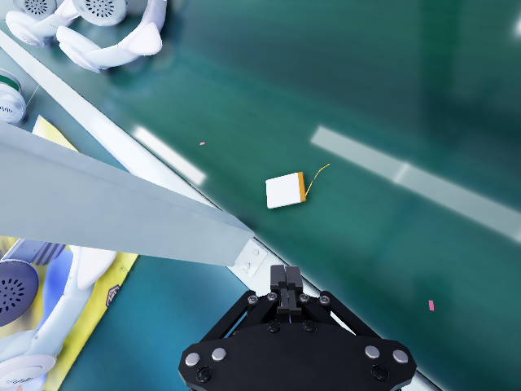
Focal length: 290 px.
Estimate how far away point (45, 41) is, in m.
0.71
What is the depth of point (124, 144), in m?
0.45
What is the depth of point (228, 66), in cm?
39.4
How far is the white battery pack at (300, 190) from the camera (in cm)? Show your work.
Real size ≈ 3.0 cm
Edge pixels: (295, 173), (303, 201)
Size in pixels = √((303 − 295)² + (201 − 173)²) = 29 px
Depth = focal length × real size / size in pixels = 290 × 3.0 / 29 = 30.0 cm
